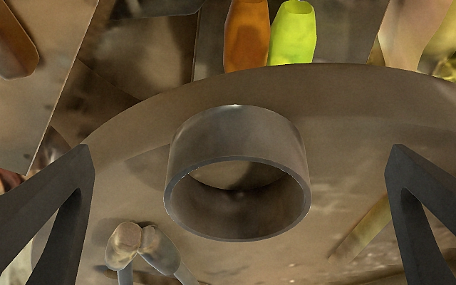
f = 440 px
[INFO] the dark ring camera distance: 168 mm
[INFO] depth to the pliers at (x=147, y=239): 236 mm
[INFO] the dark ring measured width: 56 mm
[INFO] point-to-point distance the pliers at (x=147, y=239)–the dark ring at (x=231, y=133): 98 mm
